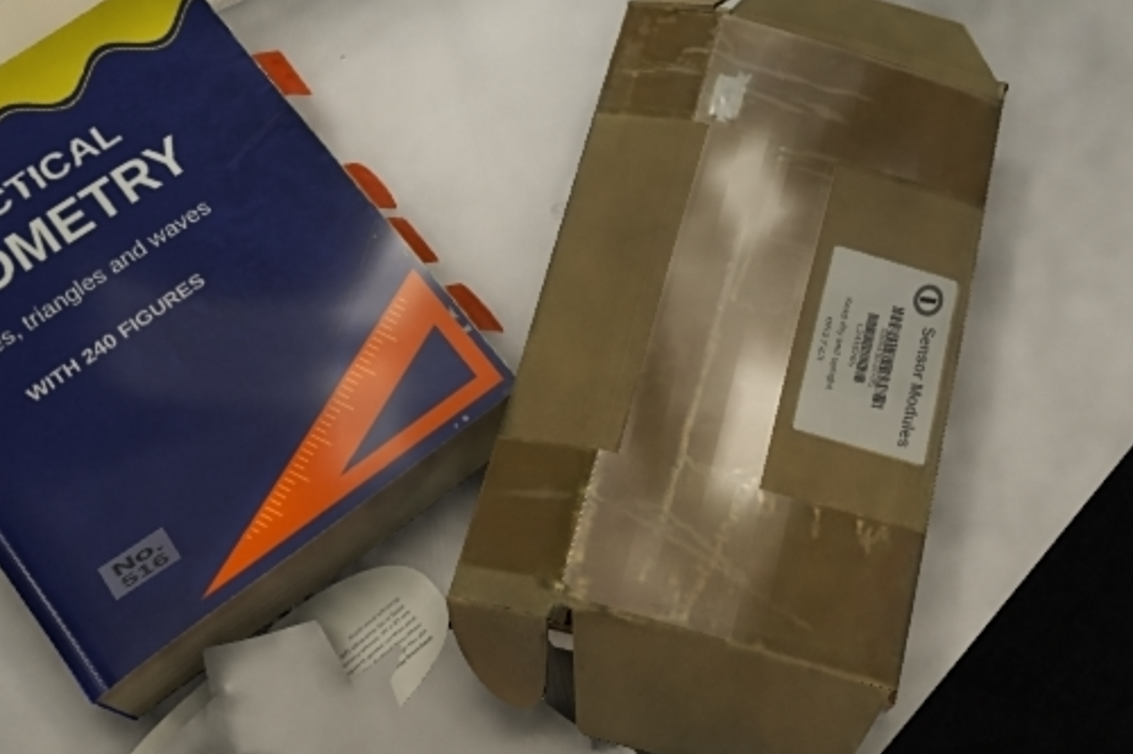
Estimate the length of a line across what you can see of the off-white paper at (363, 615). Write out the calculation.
Physical size ≈ 5.3 cm
Endpoints: (319, 593), (439, 654)
Apparent size = √((439 − 319)² + (654 − 593)²) = 135 px
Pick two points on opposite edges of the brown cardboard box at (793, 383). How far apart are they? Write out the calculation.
Physical size ≈ 15.7 cm
Endpoints: (534, 313), (944, 425)
Apparent size = √((944 − 534)² + (425 − 313)²) = 425 px
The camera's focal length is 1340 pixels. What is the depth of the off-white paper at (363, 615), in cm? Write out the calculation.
Distance = focal length × physical size ÷ apparent size = 1340 × 5.3 ÷ 135 = 52.6 cm
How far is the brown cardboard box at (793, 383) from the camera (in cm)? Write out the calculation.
Distance = focal length × physical size ÷ apparent size = 1340 × 15.7 ÷ 425 = 49.5 cm
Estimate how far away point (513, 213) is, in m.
0.571
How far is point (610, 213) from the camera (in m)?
0.507
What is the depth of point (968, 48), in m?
0.557
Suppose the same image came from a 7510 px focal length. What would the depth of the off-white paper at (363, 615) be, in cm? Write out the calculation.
Distance = focal length × physical size ÷ apparent size = 7510 × 5.3 ÷ 135 = 294.8 cm
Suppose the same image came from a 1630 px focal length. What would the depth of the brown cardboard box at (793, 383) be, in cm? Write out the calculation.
Distance = focal length × physical size ÷ apparent size = 1630 × 15.7 ÷ 425 = 60.2 cm
